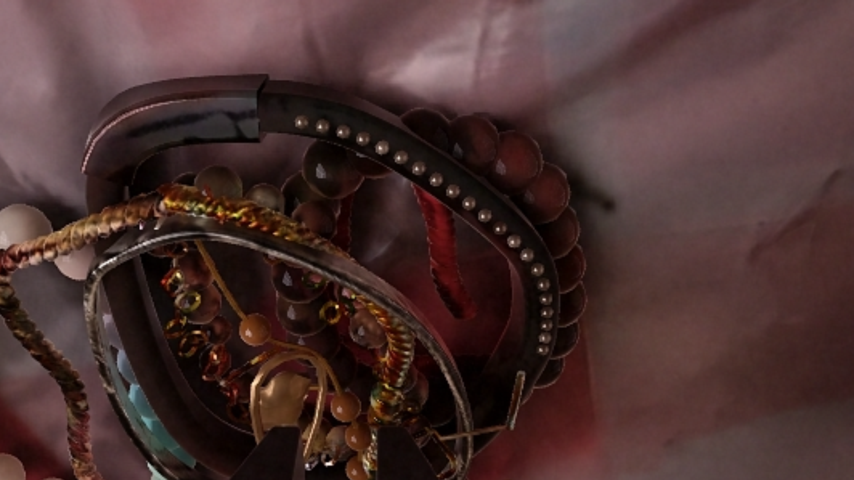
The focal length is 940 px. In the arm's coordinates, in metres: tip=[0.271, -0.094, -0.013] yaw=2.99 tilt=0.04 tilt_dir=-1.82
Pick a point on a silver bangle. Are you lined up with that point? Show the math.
Silver bangle: pixel (318, 265)
Where the gripper would land: (346, 299)
Offset right in the image: about -0.004 m
Offset up in the image: about 0.019 m
Image right, in the arm's axes = (cos(yaw), sin(yaw)) = (cos(2.99), sin(2.99)) = (-0.989, 0.151)
Image up, in the arm's axes = (-sin(yaw), cos(yaw)) = (-0.151, -0.989)
Move = offset right * image right + offset up * image up = -0.004 * (-0.989, 0.151) + 0.019 * (-0.151, -0.989) = (0.001, -0.019) m
Target = tip + move = (0.271, -0.094) + (0.001, -0.019) = (0.272, -0.113) m
Distance to move = sqrt(0.001^2 + (-0.019)^2) = 0.019 m
Lined up (within 0.02 m)? 0.019 < 0.02, so yes
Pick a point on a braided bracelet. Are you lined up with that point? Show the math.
Braided bracelet: pixel (252, 214)
Where the gripper would land: (346, 299)
Offset right in the image: about -0.013 m
Offset up in the image: about 0.023 m
Image right, in the arm's axes = (cos(yaw), sin(yaw)) = (cos(2.99), sin(2.99)) = (-0.989, 0.151)
Image up, in the arm's axes = (-sin(yaw), cos(yaw)) = (-0.151, -0.989)
Move = offset right * image right + offset up * image up = -0.013 * (-0.989, 0.151) + 0.023 * (-0.151, -0.989) = (0.009, -0.025) m
Target = tip + move = (0.271, -0.094) + (0.009, -0.025) = (0.280, -0.119) m
Distance to move = sqrt(0.009^2 + (-0.025)^2) = 0.027 m
Lined up (within 0.02 m)? 0.027 >= 0.02, so no
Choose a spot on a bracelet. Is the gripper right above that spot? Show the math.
Bracelet: pixel (207, 301)
Where the gripper would land: (346, 299)
Offset right in the image: about -0.023 m
Offset up in the image: about 0.003 m
Image right, in the arm's axes = (cos(yaw), sin(yaw)) = (cos(2.99), sin(2.99)) = (-0.989, 0.151)
Image up, in the arm's axes = (-sin(yaw), cos(yaw)) = (-0.151, -0.989)
Move = offset right * image right + offset up * image up = -0.023 * (-0.989, 0.151) + 0.003 * (-0.151, -0.989) = (0.022, -0.006) m
Target = tip + move = (0.271, -0.094) + (0.022, -0.006) = (0.293, -0.100) m
Distance to move = sqrt(0.022^2 + (-0.006)^2) = 0.023 m
Lined up (within 0.02 m)? 0.023 >= 0.02, so no
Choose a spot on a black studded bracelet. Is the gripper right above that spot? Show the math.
Black studded bracelet: pixel (206, 113)
Where the gripper would land: (346, 299)
Offset right in the image: about -0.019 m
Offset up in the image: about 0.037 m
Image right, in the arm's axes = (cos(yaw), sin(yaw)) = (cos(2.99), sin(2.99)) = (-0.989, 0.151)
Image up, in the arm's axes = (-sin(yaw), cos(yaw)) = (-0.151, -0.989)
Move = offset right * image right + offset up * image up = -0.019 * (-0.989, 0.151) + 0.037 * (-0.151, -0.989) = (0.013, -0.039) m
Target = tip + move = (0.271, -0.094) + (0.013, -0.039) = (0.284, -0.133) m
Distance to move = sqrt(0.013^2 + (-0.039)^2) = 0.041 m
Lined up (within 0.02 m)? 0.041 >= 0.02, so no
